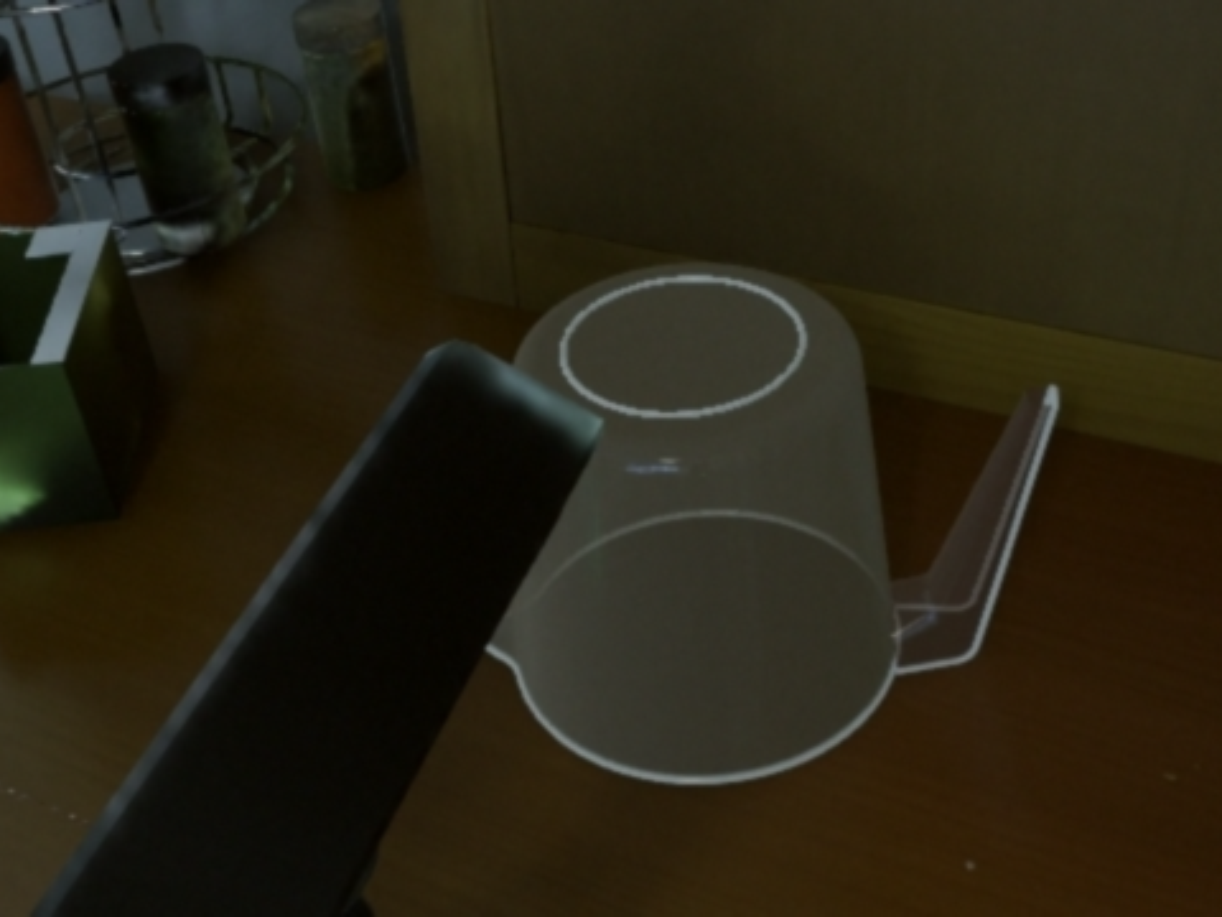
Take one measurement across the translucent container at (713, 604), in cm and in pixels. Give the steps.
Actual size: about 15.9 cm
Edges: (656, 781), (816, 293)
Size in the image = sqrt((816 - 656)^2 + (781 - 293)^2) = 514 px
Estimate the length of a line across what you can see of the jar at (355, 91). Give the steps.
Actual size: about 4.1 cm
Edges: (310, 102), (393, 83)
Size in the image = sqrt((393 - 310)^2 + (102 - 83)^2) = 85 px
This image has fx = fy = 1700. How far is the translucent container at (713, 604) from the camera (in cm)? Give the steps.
Depth = focal length * actual size / size in the image = 1700 * 15.9 / 514 = 52.6 cm
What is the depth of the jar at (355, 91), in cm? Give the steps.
Depth = focal length * actual size / size in the image = 1700 * 4.1 / 85 = 82.0 cm
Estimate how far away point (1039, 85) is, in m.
0.584
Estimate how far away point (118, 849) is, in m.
0.213
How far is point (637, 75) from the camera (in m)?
0.660
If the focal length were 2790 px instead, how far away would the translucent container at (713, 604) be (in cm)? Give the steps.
Depth = focal length * actual size / size in the image = 2790 * 15.9 / 514 = 86.3 cm
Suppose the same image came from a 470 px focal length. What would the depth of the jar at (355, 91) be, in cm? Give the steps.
Depth = focal length * actual size / size in the image = 470 * 4.1 / 85 = 22.7 cm
